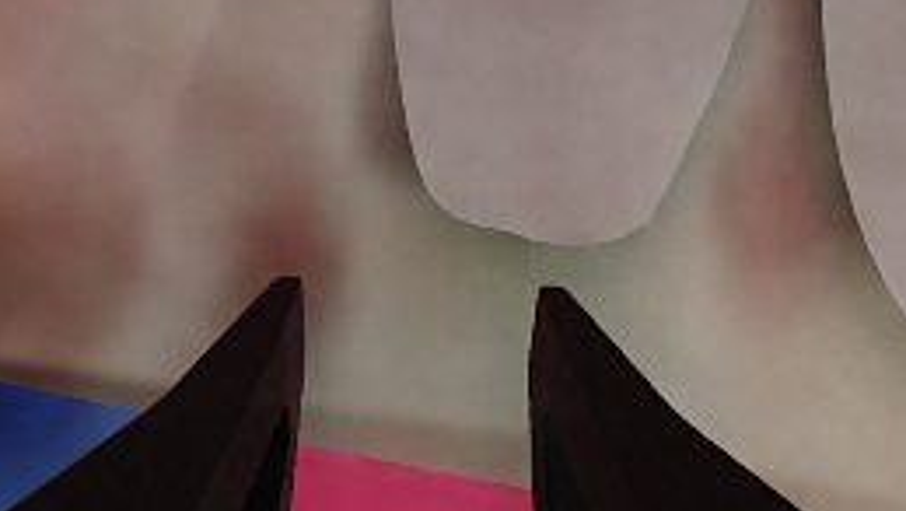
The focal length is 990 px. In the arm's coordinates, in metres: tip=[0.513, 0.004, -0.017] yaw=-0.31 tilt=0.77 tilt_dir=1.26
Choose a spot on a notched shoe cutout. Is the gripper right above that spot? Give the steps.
Notched shoe cutout: pixel (543, 19)
Going straight down, the gripper lands at: (416, 324)
Gap right in the image ≈ 0.018 m
Gap up in the image ≈ 0.046 m
Image right, in the arm's axes = (cos(yaw), sin(yaw)) = (cos(-0.31), sin(-0.31)) = (0.952, -0.305)
Image up, in the arm's axes = (-sin(yaw), cos(yaw)) = (0.305, 0.952)
Move = gap right × image right + gap up × image up = 0.018 × (0.952, -0.305) + 0.046 × (0.305, 0.952) = (0.031, 0.038) m
Goal = tip + move = (0.513, 0.004) + (0.031, 0.038) = (0.544, 0.042) m
Length of the move = √(0.031² + 0.038²) = 0.049 m
Lined up (within 0.02 m)? 0.049 ≥ 0.02, so no
